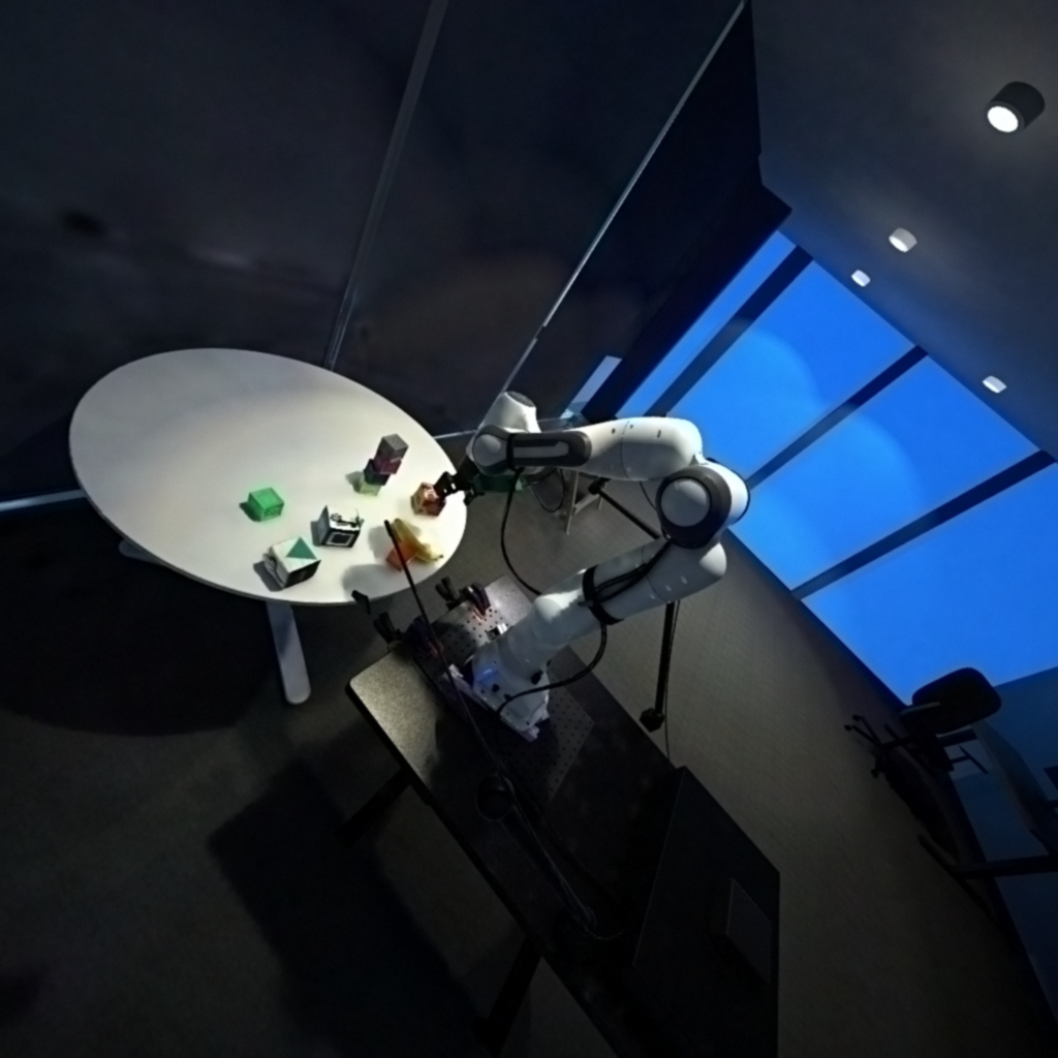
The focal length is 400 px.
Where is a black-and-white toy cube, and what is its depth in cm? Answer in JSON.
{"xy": [344, 531], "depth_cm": 101.6}
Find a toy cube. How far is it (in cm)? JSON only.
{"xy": [294, 566], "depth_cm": 88.1}
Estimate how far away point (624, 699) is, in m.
2.36
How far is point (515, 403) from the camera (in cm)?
83.6
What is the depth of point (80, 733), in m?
1.10
